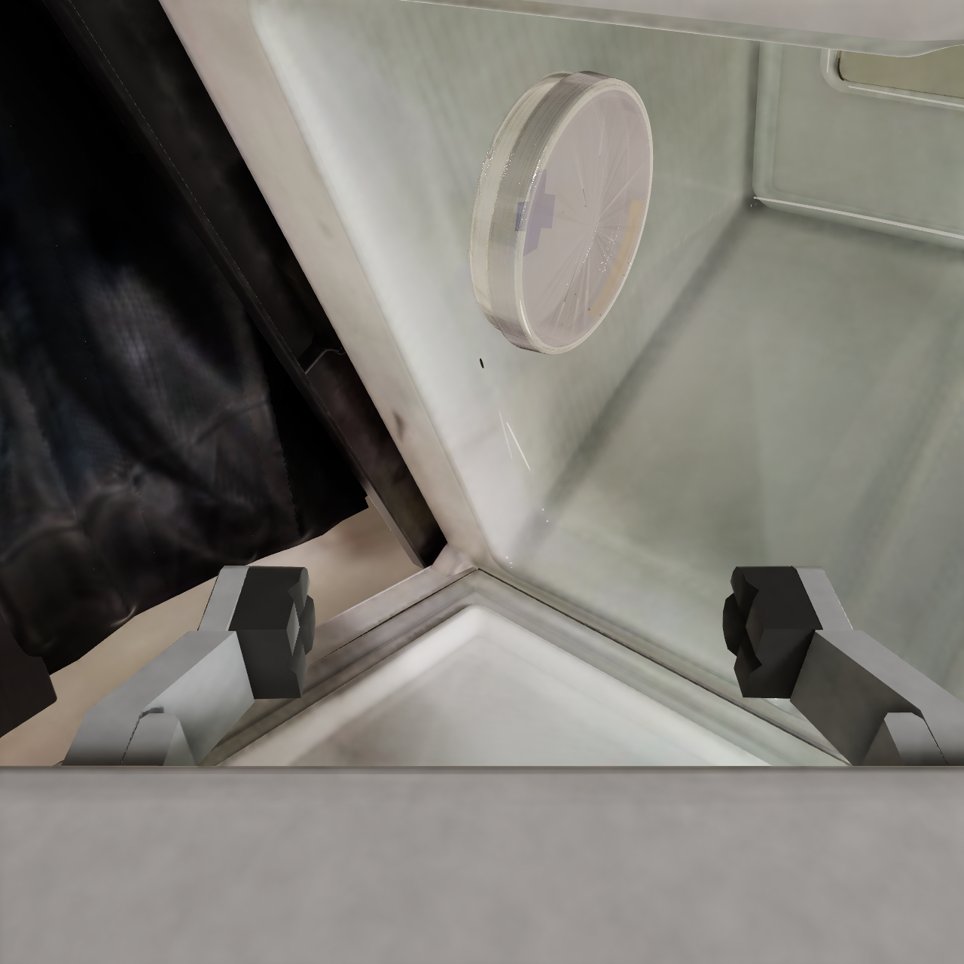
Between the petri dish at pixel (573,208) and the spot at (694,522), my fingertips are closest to the petri dish at pixel (573,208).
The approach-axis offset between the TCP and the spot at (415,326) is 5.0 inches.
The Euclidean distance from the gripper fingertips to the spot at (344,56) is 5.3 inches.
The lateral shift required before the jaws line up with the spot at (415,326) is 1.1 inches left.
